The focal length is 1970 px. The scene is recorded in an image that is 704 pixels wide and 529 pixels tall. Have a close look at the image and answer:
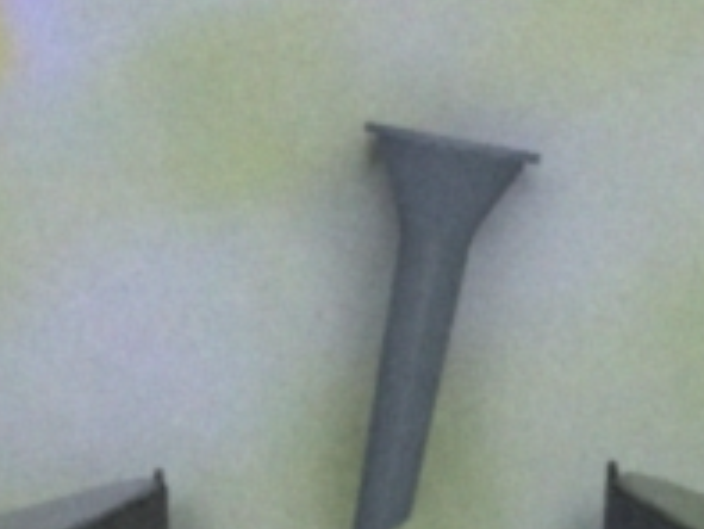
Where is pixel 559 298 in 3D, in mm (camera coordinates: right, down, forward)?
(24, 4, 232)

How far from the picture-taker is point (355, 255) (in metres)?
0.232

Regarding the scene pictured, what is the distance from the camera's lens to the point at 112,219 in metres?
0.233

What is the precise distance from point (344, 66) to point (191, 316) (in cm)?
3.5

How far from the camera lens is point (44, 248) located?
0.232 meters

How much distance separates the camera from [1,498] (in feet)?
0.754

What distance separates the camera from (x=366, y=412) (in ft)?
0.757

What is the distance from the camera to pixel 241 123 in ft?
0.767

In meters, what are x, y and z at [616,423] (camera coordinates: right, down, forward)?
(0.031, 0.018, 0.230)

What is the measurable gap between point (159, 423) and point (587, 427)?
5.0cm

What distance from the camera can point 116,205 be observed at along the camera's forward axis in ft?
0.764

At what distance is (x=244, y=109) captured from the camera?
23.4 centimetres

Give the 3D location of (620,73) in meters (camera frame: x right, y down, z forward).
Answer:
(0.032, -0.023, 0.234)

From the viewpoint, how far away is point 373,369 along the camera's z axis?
231 mm
